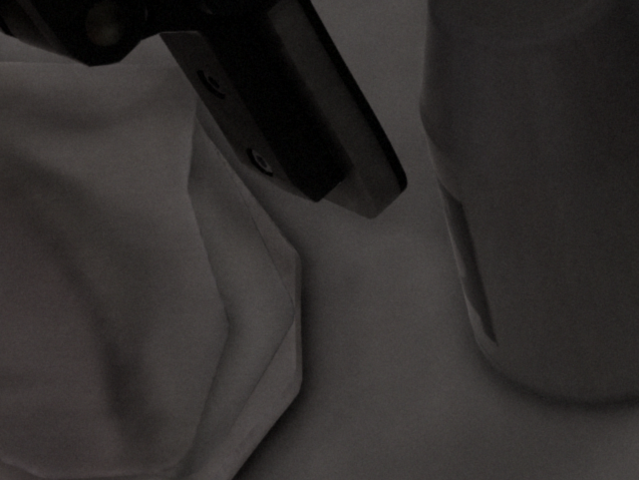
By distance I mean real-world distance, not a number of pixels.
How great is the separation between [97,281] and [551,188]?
96 mm

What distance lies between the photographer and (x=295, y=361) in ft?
1.049

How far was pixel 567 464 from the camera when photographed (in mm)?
303

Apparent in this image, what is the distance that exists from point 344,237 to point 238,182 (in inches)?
0.84

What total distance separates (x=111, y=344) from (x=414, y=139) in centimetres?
6.8

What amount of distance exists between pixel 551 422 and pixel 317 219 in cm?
6.4

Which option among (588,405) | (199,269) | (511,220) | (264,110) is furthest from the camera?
(199,269)

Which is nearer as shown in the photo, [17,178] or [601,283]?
[601,283]

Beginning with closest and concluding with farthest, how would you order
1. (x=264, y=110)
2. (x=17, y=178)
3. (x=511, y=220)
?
(x=264, y=110)
(x=511, y=220)
(x=17, y=178)

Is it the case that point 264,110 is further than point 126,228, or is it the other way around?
point 126,228

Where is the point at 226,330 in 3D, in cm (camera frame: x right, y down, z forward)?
(-1.5, 1.5, 32.4)

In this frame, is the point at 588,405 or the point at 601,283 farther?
the point at 588,405

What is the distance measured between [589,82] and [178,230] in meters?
0.099

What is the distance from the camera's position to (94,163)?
359 millimetres

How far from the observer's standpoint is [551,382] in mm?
307

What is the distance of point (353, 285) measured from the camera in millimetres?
337

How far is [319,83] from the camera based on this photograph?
25.9cm

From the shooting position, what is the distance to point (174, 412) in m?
0.315

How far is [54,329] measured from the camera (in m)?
0.334

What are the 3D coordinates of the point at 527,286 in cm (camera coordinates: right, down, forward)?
(3.1, 0.7, 29.1)

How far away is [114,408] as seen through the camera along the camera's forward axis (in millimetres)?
319

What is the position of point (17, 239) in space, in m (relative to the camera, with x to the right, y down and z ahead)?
(-0.053, 0.000, 0.351)

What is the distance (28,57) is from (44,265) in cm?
7.0
